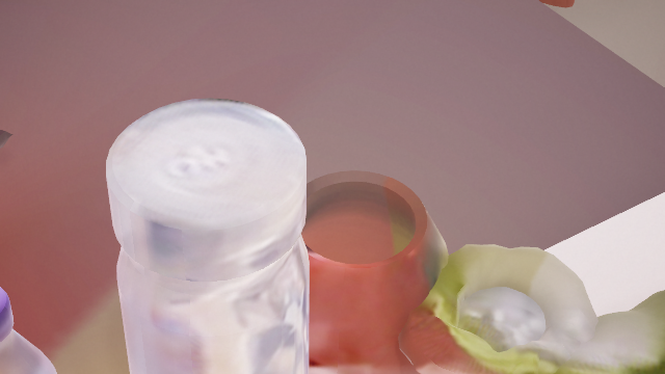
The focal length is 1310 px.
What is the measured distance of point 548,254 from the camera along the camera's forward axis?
68.7 cm

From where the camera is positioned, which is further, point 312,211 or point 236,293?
point 312,211

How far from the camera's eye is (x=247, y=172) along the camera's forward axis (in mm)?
533

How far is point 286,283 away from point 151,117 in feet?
0.299

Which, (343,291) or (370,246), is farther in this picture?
(370,246)

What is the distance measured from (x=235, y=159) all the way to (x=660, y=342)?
23.4 centimetres

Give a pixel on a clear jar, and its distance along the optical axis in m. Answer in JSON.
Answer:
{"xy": [214, 317], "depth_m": 0.548}

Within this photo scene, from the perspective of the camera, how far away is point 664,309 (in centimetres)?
65.9

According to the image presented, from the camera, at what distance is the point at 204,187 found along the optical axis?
0.527 metres

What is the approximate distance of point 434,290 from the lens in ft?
2.176

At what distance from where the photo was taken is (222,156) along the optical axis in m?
0.541

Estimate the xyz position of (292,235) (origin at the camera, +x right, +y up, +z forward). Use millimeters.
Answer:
(-17, -20, 543)

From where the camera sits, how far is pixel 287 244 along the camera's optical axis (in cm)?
54.2

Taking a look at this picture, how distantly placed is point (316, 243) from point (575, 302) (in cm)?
14.9

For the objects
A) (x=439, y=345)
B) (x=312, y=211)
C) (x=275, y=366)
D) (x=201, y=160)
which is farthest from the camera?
(x=312, y=211)

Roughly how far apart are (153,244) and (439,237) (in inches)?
7.95

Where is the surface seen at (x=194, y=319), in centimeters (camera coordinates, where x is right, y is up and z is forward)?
(-5.8, -5.5, 54.8)

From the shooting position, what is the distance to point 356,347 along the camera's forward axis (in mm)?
659
